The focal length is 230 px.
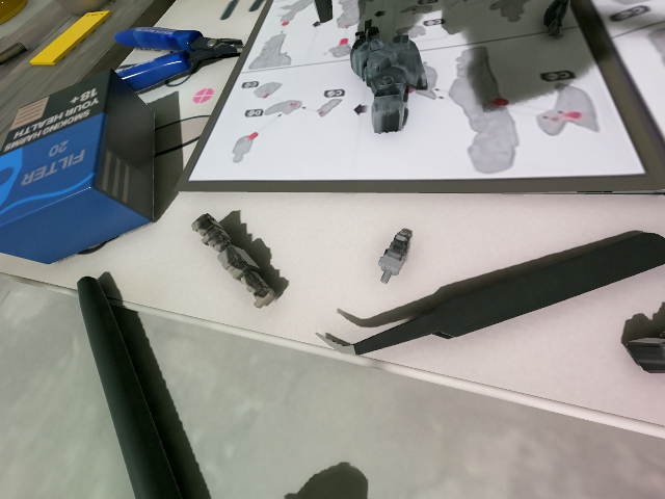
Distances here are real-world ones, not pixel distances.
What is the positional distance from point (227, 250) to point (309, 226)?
0.103ft

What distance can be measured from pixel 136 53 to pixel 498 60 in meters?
0.26

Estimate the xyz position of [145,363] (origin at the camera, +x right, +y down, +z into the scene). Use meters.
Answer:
(-0.068, 0.042, 0.084)

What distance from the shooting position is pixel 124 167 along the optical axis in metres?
0.10

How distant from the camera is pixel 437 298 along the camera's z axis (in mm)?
72

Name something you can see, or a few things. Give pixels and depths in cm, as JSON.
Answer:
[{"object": "black hobby knife", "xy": [114, 371], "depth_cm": 7.5}, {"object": "yellow flat bar", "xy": [68, 36], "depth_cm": 22.8}, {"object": "small blue box", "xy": [69, 208], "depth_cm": 8.7}, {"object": "black tweezers", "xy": [474, 305], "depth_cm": 6.2}, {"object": "blue side nippers", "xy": [135, 76], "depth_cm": 14.8}, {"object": "gray joint", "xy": [388, 264], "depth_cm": 7.2}]

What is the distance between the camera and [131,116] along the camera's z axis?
0.394 ft

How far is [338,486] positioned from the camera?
0.06m

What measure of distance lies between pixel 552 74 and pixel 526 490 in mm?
142

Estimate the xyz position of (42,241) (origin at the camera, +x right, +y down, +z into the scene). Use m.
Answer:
(-0.122, -0.003, 0.096)

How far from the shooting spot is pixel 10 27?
28.9 cm

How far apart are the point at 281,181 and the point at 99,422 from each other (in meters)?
0.11

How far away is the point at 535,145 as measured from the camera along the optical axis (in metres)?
0.08

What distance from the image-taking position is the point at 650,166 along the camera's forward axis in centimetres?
7.1

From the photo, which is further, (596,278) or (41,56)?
(41,56)

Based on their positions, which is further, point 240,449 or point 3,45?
point 3,45

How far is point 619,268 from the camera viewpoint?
0.06 metres
